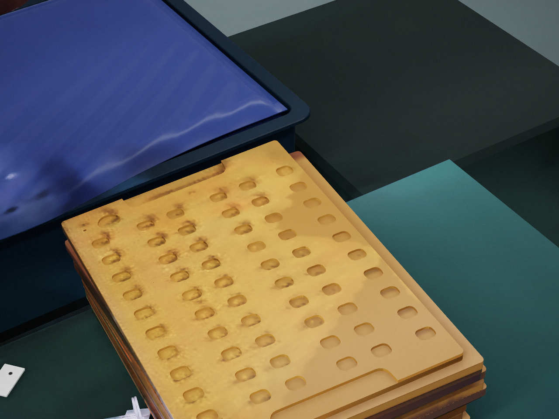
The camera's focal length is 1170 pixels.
- i need the depth for the spot at x=276, y=109
Tell me briefly.
- 1.322 metres, roughly.
- i need the depth for the spot at x=56, y=160
Tell me briefly.
- 1.247 metres.
- Compare the depth of the spot at x=169, y=387 and the spot at x=291, y=173. Which is farther? Tell me briefly.
- It's the spot at x=291, y=173.
- What distance separates the spot at x=498, y=352 from the camera? Tell me briefly.
- It's 1.074 metres away.
- depth of the spot at x=295, y=221
Tell me briefly.
- Estimated at 0.989 metres.
- distance camera the spot at x=323, y=356
Tell me briefly.
- It's about 0.867 metres away.
- How far apart, point to point, are the spot at x=323, y=356 and the spot at x=276, y=109? Tell me briefly.
- It comes to 0.507 metres.
- From the spot at x=56, y=160, how far is the spot at x=295, y=221? Tell me briefly.
- Roughly 0.366 metres.
